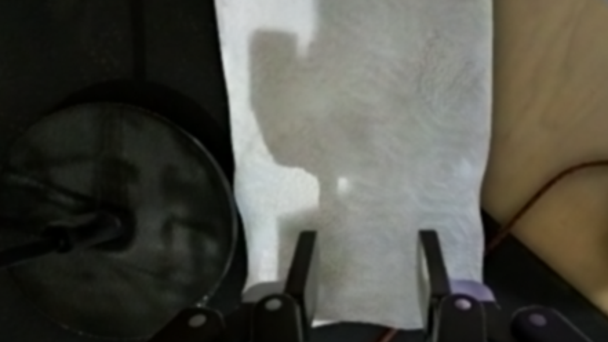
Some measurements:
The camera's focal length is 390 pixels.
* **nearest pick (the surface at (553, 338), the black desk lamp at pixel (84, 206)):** The surface at (553, 338)
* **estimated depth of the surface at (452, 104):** 7.1 inches
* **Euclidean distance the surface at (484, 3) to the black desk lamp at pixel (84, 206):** 8.7 inches
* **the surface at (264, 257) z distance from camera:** 7.8 inches
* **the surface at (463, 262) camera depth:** 6.9 inches
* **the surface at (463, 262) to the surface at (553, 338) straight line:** 3.7 inches
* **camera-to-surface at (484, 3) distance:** 7.4 inches
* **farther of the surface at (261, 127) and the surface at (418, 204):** The surface at (261, 127)
